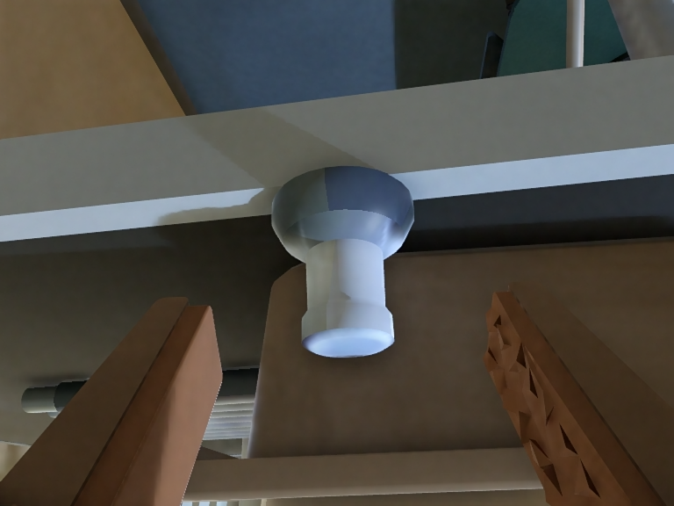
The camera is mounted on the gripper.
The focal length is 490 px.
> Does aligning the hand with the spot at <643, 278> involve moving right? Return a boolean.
True
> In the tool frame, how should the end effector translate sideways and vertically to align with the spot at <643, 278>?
Right 7.5 cm, down 1.7 cm.
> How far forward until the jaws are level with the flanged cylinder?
About 3.5 cm.
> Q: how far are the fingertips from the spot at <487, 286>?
About 6.9 cm.
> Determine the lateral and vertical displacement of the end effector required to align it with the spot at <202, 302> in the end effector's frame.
Left 4.8 cm, down 4.5 cm.
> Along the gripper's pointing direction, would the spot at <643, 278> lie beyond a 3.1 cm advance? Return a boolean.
True
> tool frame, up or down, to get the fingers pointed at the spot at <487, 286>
Down.
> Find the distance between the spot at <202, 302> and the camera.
About 16.9 cm.
